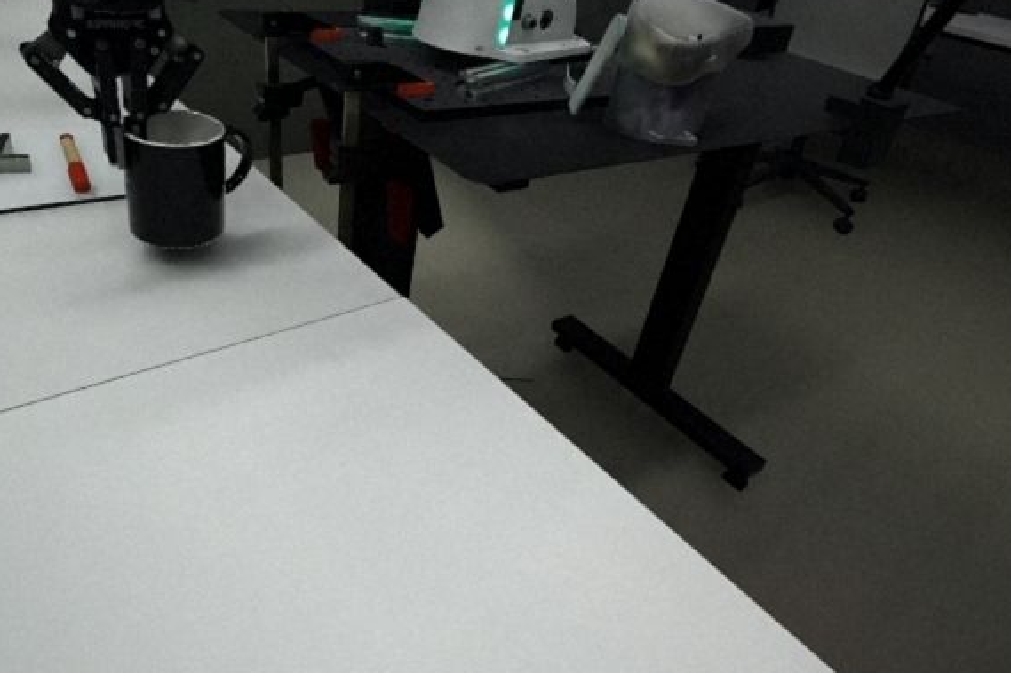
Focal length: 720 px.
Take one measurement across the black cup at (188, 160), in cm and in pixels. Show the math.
Physical size ≈ 12.3 cm
Endpoints: (188, 110), (188, 248)
Apparent size = 248 - 110 = 138 px
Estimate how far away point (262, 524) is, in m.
0.419
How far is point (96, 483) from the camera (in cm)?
42.9
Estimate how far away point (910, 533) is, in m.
1.474
